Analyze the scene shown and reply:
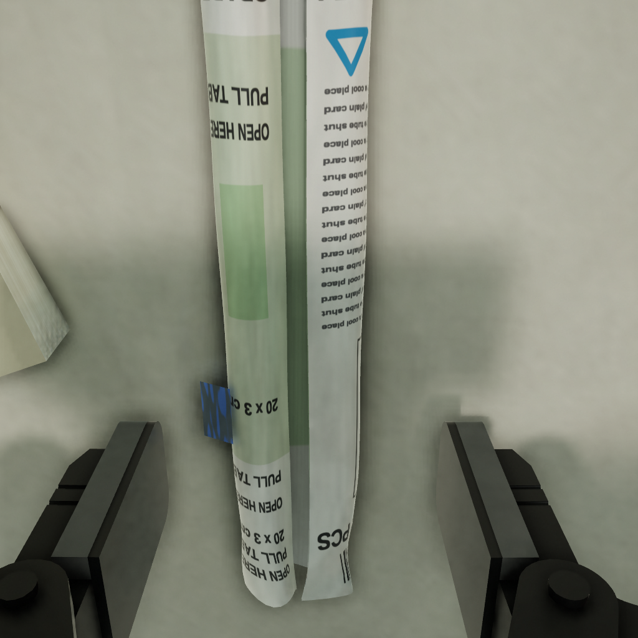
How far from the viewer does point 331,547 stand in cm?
14.2

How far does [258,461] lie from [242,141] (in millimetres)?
61

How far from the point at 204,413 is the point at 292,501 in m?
0.03

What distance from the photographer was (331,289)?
11.8cm

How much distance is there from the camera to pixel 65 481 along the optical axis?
116 millimetres

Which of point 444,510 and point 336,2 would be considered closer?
point 336,2

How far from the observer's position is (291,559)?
0.485 ft

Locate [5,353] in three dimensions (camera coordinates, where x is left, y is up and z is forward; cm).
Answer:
(5.5, -0.6, 12.3)

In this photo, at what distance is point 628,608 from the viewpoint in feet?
0.30

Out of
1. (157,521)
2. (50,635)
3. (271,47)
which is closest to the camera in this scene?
(50,635)

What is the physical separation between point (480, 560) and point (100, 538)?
54mm

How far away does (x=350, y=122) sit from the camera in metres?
0.11

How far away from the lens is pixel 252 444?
0.433ft

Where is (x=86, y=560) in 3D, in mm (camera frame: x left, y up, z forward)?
(32, -33, 95)

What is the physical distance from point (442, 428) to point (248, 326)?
4.1 centimetres

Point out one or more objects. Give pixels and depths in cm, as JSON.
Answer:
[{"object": "white printed tube", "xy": [295, 111], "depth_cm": 11.8}]

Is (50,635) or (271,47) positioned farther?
(271,47)

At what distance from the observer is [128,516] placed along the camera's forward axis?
0.355ft
